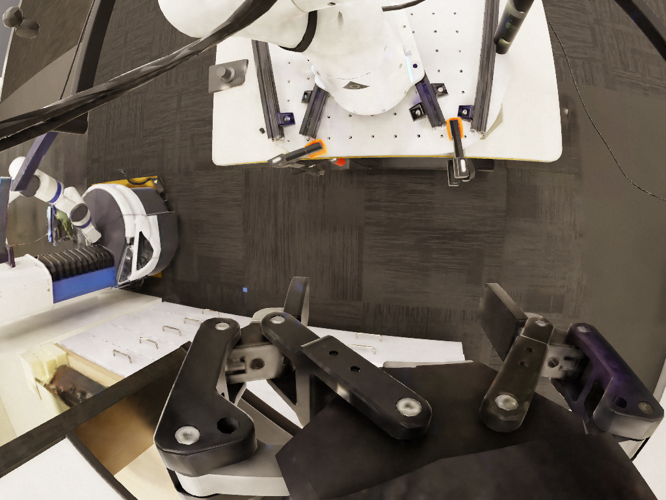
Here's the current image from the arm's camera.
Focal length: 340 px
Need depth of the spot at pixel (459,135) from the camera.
The spot at pixel (459,135) sits about 20.0 in away.
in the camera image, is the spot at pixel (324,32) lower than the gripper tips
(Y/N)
N.
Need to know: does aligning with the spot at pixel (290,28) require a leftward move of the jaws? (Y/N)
Y
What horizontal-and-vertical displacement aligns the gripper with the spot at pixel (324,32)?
Approximately 1.7 in to the left and 7.2 in up.
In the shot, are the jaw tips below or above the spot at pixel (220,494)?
In the shot, the jaw tips are above the spot at pixel (220,494).
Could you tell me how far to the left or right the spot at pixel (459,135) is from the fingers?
About 6.6 in to the right.
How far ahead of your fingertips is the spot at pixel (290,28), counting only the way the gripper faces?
6.4 in or so.
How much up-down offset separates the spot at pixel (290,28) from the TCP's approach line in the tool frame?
You need 7.0 in up.
